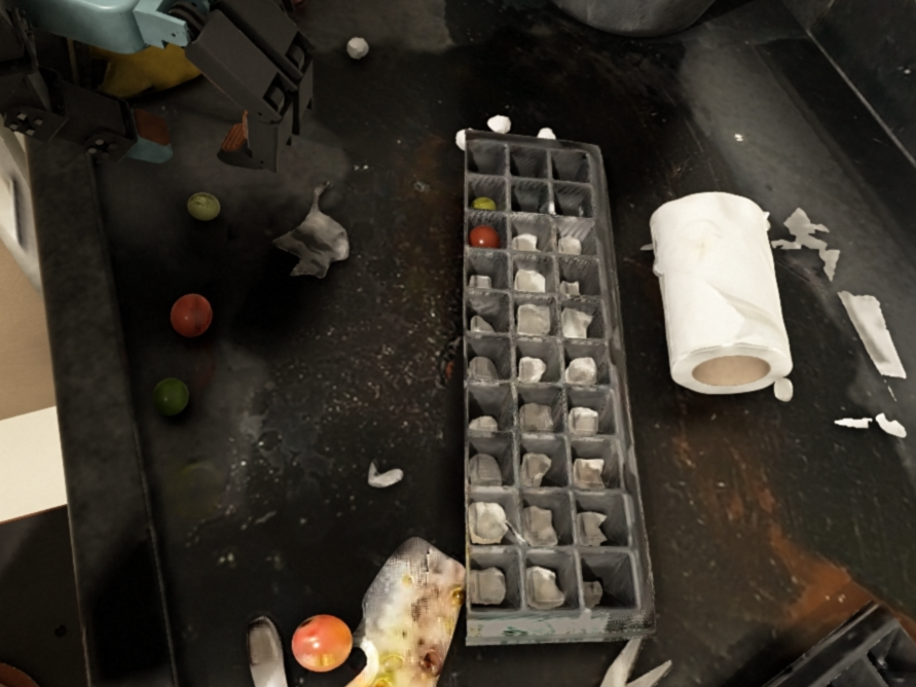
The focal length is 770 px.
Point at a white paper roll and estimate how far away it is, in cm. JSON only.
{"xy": [705, 266], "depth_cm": 43.2}
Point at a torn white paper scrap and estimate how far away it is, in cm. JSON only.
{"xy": [873, 335], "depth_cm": 48.5}
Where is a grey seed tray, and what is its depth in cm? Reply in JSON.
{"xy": [528, 170], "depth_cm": 50.0}
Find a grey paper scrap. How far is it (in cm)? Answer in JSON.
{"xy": [312, 244], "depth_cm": 46.8}
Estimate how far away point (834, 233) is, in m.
0.531
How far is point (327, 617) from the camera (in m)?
0.350
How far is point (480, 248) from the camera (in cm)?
44.1
